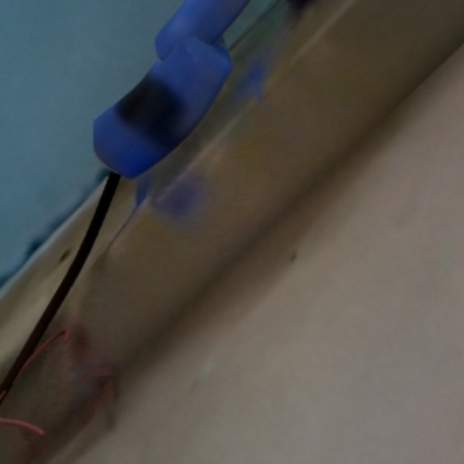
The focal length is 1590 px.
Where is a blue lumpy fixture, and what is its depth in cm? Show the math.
Position in the image: (200, 40)
Edges: (154, 42), (221, 91)
Size in the image = sqrt((221 - 154)^2 + (91 - 42)^2) = 83 px
Real size: about 2.8 cm
Distance = focal length * real size / size in the image = 1590 * 2.8 / 83 = 53.6 cm
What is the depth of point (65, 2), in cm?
55.5
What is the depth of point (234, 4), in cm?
51.4
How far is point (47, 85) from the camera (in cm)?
57.7
